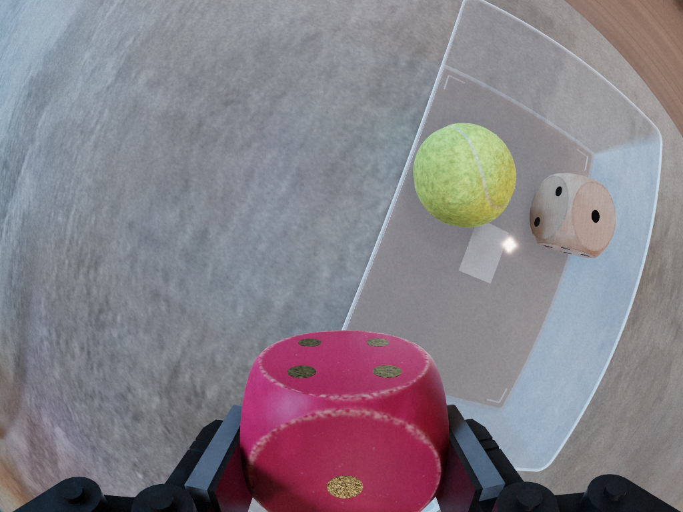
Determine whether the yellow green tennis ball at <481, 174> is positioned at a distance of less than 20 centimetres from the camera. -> yes
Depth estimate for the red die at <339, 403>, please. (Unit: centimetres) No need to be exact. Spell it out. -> six centimetres
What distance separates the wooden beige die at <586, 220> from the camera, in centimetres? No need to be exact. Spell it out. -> sixteen centimetres
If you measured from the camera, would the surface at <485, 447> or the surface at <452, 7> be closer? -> the surface at <485, 447>
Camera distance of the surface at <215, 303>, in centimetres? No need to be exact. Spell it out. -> twenty-two centimetres
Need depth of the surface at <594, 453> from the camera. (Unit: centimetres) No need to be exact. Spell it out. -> twenty-three centimetres
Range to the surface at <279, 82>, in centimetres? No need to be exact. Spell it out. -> twenty centimetres
